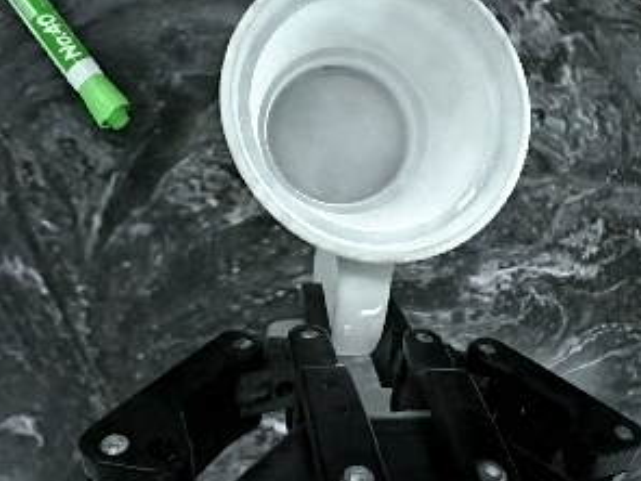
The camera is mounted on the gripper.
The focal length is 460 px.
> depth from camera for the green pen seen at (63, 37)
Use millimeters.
189 millimetres.
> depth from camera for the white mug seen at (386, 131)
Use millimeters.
213 millimetres.
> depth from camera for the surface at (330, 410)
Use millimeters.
86 millimetres.
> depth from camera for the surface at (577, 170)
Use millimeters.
246 millimetres.
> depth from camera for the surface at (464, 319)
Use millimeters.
250 millimetres.
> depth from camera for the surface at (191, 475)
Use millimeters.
76 millimetres.
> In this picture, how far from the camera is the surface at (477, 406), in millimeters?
92 millimetres.
